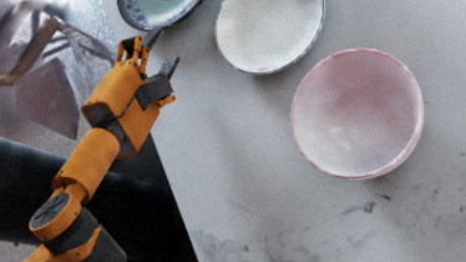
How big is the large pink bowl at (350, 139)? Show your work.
Actual size ≈ 15.2 cm
Opposite edges: (290, 114), (423, 114)
Apparent size = 423 − 290 = 133 px
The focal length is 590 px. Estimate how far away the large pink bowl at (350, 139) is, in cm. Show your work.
Depth = focal length × actual size ÷ apparent size = 590 × 15.2 ÷ 133 = 67.4 cm
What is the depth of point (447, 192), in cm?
65.4
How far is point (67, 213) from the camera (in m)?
0.573
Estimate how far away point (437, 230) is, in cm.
64.6
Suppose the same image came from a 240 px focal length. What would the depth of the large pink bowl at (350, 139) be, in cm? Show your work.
Depth = focal length × actual size ÷ apparent size = 240 × 15.2 ÷ 133 = 27.4 cm
